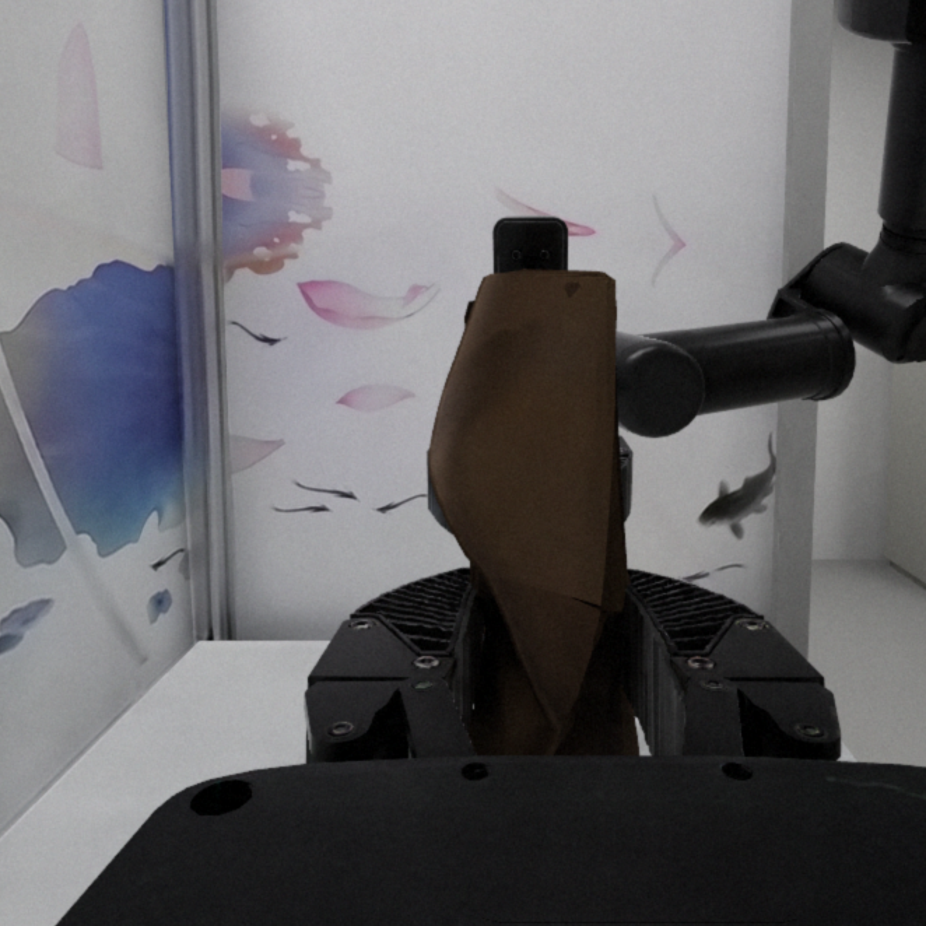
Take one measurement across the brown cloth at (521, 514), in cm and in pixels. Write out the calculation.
Actual span ≈ 4.1 cm
Edges: (444, 518), (623, 509)
Span in pixels = √((623 - 444)² + (518 - 509)²) = 179 px
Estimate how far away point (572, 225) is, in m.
0.77
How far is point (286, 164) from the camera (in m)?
0.76
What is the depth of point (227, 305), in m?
0.78
